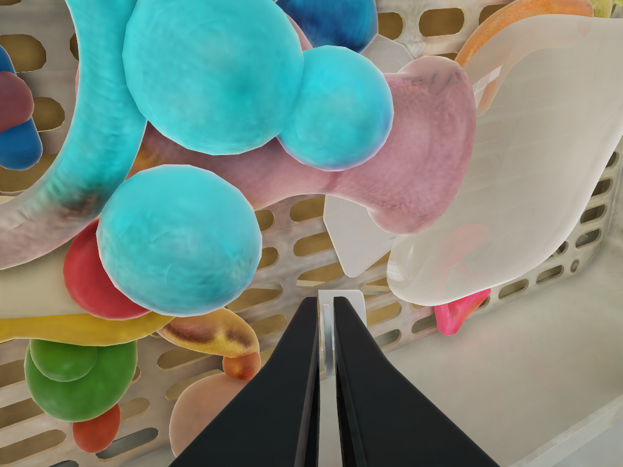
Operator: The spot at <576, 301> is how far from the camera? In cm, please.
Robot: Roughly 24.3 cm
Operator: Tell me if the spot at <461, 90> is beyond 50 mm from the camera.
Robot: Yes
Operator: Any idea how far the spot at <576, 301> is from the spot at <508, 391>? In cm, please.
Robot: Roughly 8.6 cm
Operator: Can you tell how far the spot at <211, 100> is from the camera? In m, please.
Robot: Roughly 0.061 m
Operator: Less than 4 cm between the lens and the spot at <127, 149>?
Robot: No
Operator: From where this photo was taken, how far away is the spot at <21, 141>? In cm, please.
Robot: Roughly 10.6 cm
